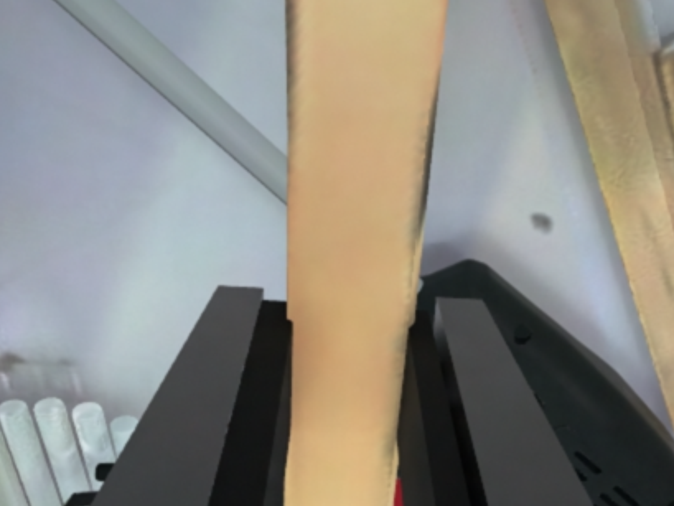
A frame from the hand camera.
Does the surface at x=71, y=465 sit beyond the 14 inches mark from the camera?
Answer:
no
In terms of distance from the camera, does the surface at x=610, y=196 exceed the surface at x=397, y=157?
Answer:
yes
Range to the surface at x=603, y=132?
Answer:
Estimated at 7.0 inches.
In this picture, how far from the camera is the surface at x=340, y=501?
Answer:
Close to 3.4 inches.
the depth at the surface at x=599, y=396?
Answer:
The depth is 7.7 inches.
